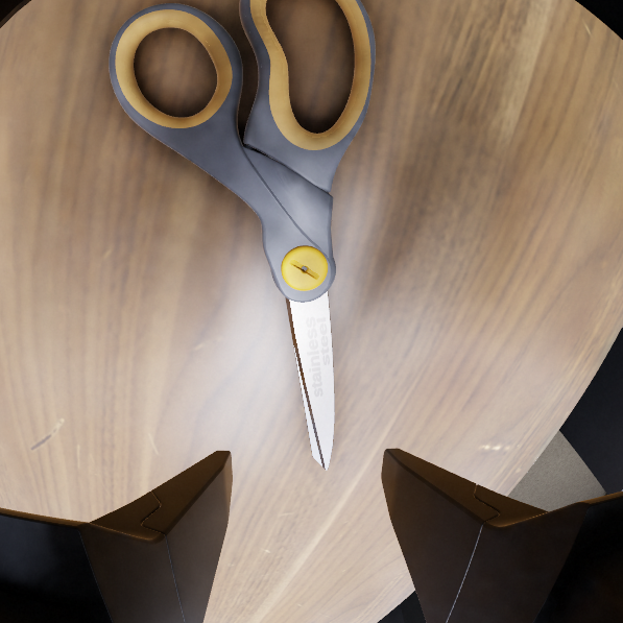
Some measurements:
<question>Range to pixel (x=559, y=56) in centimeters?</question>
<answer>11.6 cm</answer>
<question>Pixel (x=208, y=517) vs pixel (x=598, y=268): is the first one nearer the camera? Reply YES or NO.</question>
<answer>YES</answer>
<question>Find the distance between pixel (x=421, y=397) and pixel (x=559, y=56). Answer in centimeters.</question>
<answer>16.6 cm</answer>
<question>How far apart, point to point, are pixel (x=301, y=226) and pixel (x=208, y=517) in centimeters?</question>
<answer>9.1 cm</answer>
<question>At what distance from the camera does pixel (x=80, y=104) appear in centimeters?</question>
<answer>10.9 cm</answer>
